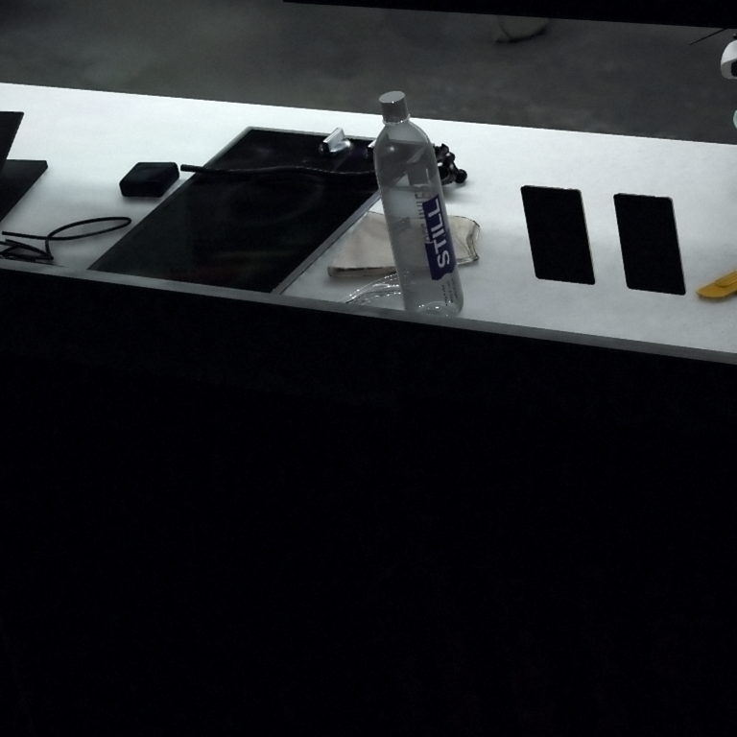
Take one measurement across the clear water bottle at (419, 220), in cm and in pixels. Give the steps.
True size ≈ 7.2 cm
Edge pixels: (386, 227), (447, 215)
Apparent size = √((447 - 386)² + (227 - 215)²) = 62 px
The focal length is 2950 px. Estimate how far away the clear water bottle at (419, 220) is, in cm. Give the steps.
Distance from the camera = focal length × true size / apparent size = 2950 × 7.2 / 62 = 342.6 cm
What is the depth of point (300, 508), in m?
3.755
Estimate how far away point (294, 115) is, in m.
4.134
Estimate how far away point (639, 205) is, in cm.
308.7
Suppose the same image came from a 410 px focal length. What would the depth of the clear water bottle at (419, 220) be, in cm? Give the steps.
Distance from the camera = focal length × true size / apparent size = 410 × 7.2 / 62 = 47.6 cm
